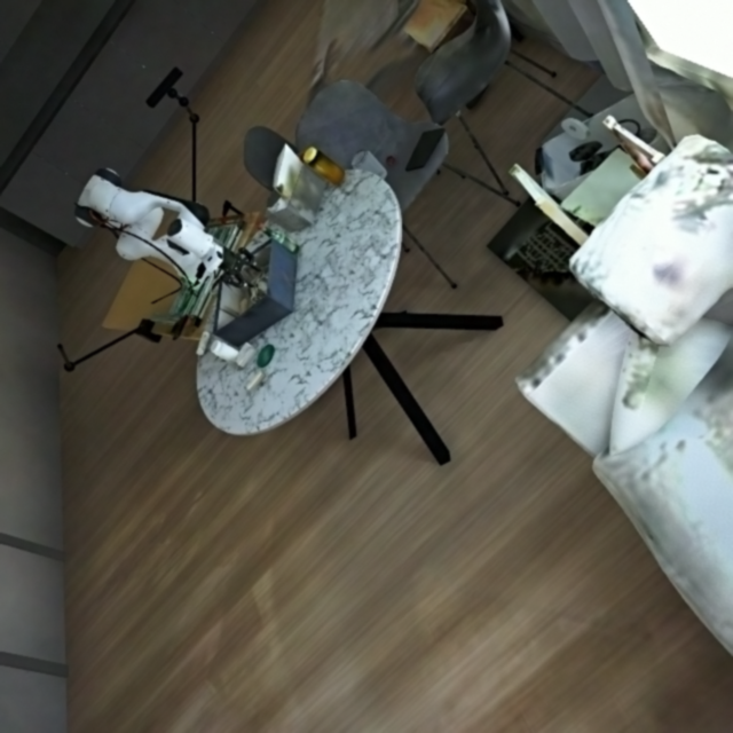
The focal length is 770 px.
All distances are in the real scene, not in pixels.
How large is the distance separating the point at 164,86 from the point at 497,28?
1.283m

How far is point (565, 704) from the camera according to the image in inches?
85.00

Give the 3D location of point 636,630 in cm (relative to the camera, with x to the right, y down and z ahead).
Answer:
(74.2, 72.7, 210.9)

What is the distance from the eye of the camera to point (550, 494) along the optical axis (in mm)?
2494

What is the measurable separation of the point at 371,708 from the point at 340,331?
1.307 meters

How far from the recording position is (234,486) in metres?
3.812

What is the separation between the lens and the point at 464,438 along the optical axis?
2.865 metres

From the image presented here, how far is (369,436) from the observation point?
325.0 cm

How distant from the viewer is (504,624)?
7.892ft

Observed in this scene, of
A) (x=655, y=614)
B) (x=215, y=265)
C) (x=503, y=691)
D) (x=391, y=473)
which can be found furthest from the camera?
(x=391, y=473)

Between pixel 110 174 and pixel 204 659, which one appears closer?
pixel 110 174

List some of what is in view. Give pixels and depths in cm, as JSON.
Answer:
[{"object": "chair", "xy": [457, 77], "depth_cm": 310.1}, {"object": "clear bin", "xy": [307, 198], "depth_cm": 280.4}]

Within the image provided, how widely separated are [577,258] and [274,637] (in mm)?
2020

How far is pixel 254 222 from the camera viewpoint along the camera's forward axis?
3.247 meters

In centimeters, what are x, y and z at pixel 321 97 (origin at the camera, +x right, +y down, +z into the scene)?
(-18.4, -109.5, 312.4)

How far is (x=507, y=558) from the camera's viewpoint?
98.51 inches

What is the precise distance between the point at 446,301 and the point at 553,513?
1143mm

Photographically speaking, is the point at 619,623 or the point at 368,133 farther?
the point at 368,133
